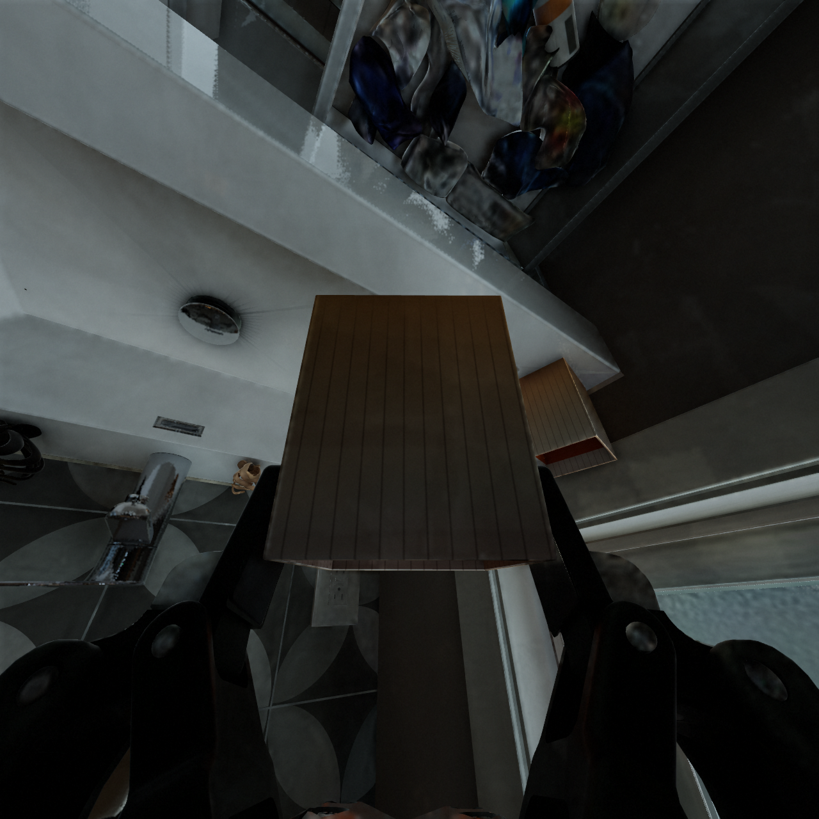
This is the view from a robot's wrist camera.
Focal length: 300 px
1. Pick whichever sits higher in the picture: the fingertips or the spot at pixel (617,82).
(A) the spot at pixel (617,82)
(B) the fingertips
A
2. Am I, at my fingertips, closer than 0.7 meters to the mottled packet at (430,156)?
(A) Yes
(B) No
A
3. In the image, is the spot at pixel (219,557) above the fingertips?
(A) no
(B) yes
A
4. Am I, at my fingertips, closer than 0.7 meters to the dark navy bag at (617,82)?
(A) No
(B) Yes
B
